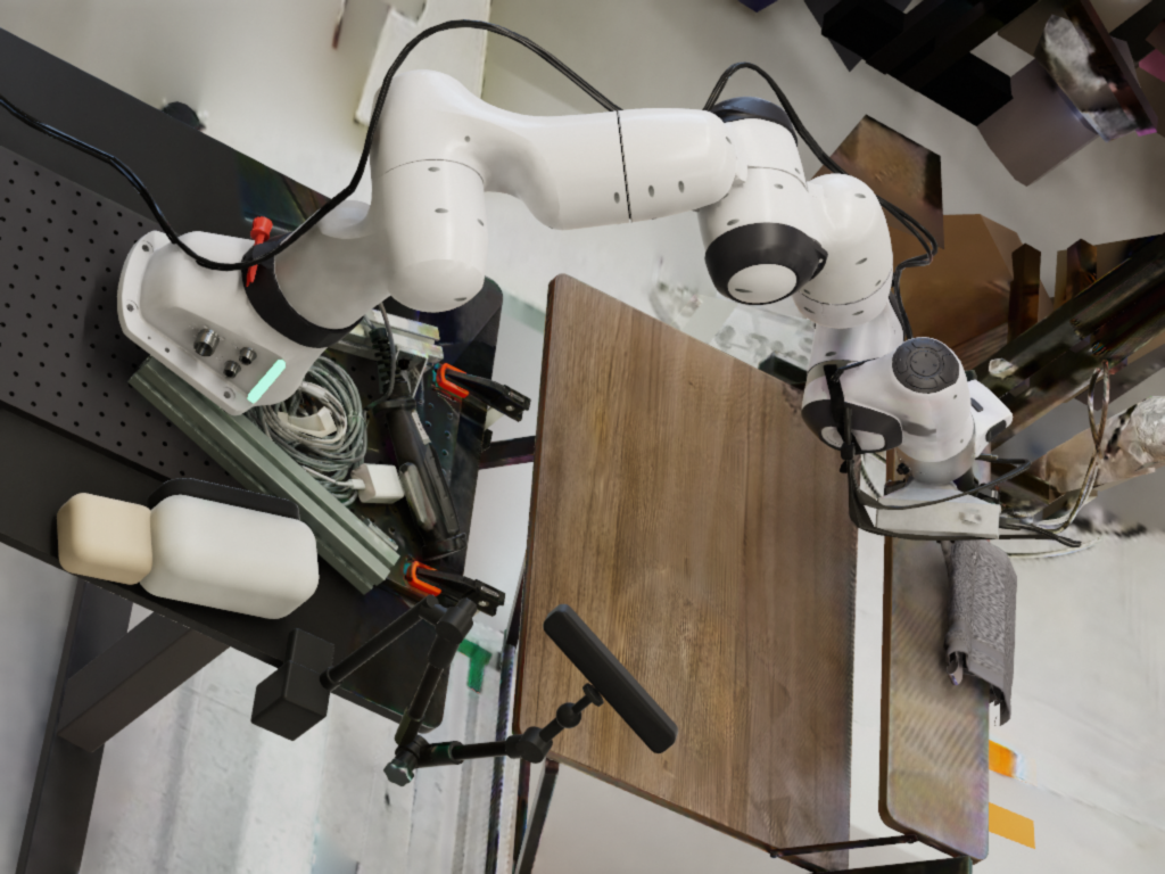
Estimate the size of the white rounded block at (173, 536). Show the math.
True span ~ 27.0 cm
Edges: (57, 513), (317, 566)
Span in pixels = sqrt((317 - 57)**2 + (566 - 513)**2) = 265 px
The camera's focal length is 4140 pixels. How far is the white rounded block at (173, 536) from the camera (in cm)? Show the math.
Distance = focal length * true span / span in pixels = 4140 * 27.0 / 265 = 421.8 cm
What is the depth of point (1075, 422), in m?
6.34
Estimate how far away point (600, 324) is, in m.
4.74
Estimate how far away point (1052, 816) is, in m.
5.90
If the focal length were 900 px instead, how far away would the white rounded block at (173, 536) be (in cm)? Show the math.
Distance = focal length * true span / span in pixels = 900 * 27.0 / 265 = 91.7 cm
